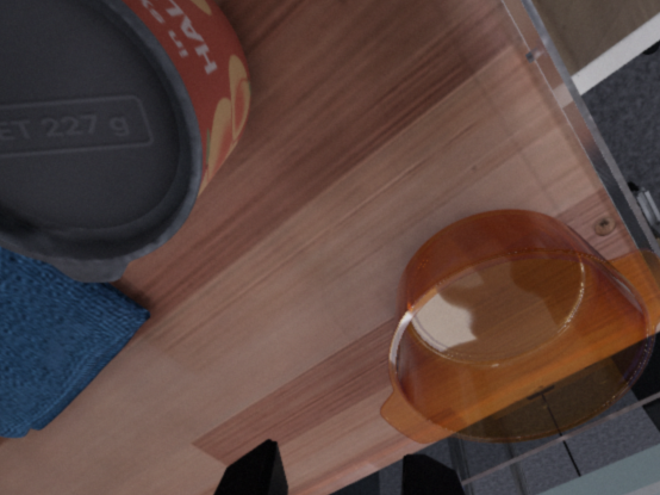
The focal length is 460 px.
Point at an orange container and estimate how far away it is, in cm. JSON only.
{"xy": [556, 351], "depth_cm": 19.4}
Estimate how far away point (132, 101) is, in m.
0.10
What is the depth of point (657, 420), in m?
0.62
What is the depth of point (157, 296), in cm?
18.5
